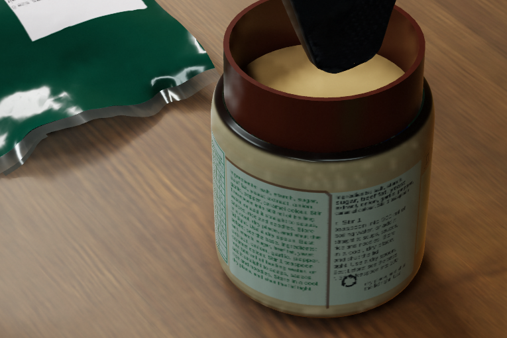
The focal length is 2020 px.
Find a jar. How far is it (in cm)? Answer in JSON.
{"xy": [301, 242], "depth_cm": 59.7}
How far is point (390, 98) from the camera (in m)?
0.57
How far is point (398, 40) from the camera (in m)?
0.61
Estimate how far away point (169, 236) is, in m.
0.66
